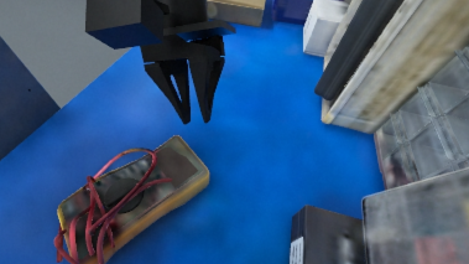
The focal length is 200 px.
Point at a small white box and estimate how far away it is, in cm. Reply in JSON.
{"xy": [326, 22], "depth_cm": 46.9}
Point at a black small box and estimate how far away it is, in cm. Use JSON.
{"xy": [323, 244], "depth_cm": 21.7}
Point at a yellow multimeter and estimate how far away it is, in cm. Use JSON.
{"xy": [182, 182], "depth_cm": 25.8}
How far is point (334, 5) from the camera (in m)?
0.52
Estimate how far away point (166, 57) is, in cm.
20.0
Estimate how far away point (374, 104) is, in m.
0.33
